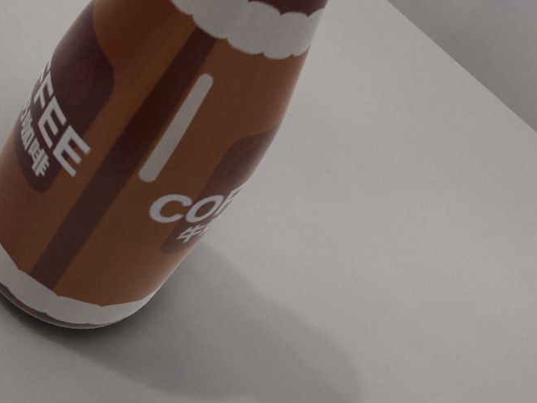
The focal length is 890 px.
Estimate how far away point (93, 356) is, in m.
0.244
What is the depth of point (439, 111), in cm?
43.2
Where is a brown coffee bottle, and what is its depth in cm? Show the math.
Pixel: (158, 47)
Endpoints: (85, 6), (275, 136)
Size in pixels = sqrt((275 - 85)**2 + (136 - 6)**2) = 230 px
Physical size ~ 5.3 cm
Distance from the camera = focal length * physical size / size in pixels = 890 * 5.3 / 230 = 20.5 cm
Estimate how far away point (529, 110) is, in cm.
48.0
